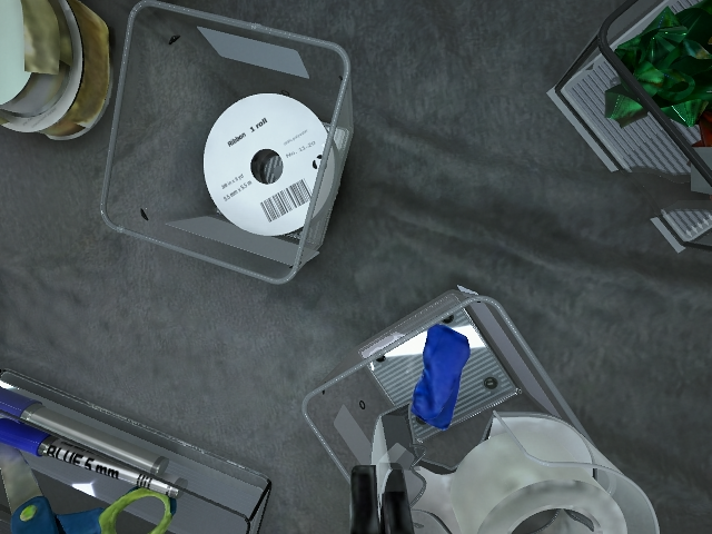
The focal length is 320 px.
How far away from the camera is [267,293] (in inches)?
8.87

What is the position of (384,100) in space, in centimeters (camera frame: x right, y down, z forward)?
(1.8, -10.3, 19.9)

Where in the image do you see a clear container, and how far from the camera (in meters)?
(160, 76), 0.155 meters

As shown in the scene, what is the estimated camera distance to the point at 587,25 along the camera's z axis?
175 millimetres

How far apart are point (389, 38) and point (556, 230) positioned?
6.00 inches

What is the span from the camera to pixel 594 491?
0.280ft

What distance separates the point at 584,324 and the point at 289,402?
202 mm

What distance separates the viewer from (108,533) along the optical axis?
0.223 meters

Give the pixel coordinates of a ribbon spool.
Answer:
(90, 39)

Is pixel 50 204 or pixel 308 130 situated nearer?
pixel 308 130

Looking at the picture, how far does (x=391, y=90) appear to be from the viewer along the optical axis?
0.645ft

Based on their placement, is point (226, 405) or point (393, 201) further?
point (226, 405)

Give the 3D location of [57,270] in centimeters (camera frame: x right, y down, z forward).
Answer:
(-23.4, 0.3, 25.0)

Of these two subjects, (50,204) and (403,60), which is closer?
(403,60)

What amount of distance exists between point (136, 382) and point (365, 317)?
193 mm

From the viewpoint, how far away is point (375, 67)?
0.640ft

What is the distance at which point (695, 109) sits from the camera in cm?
14.8

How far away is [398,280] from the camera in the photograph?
0.690 ft

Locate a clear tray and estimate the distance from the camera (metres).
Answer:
(231, 497), 0.222 metres

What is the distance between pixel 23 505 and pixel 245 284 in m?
0.224
